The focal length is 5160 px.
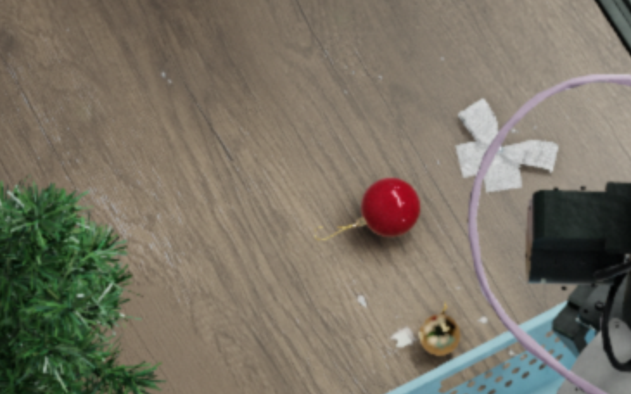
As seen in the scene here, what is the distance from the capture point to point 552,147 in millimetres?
3842

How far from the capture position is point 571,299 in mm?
3585

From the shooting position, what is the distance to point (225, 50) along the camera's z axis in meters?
3.896

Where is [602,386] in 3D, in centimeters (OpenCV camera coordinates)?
(19.6, 12.9, 352.2)

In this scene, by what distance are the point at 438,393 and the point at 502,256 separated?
15.8 cm

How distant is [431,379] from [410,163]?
0.751ft

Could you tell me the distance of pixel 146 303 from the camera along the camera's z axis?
381.0 cm

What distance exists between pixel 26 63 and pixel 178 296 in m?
0.228

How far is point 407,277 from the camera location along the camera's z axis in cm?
381.0

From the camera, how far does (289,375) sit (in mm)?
3780

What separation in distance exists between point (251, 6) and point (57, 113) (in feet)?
0.557

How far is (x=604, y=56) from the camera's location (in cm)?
388.1

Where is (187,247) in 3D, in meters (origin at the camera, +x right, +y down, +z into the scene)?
(-0.095, 0.038, 3.828)

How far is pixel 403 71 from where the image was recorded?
12.737ft
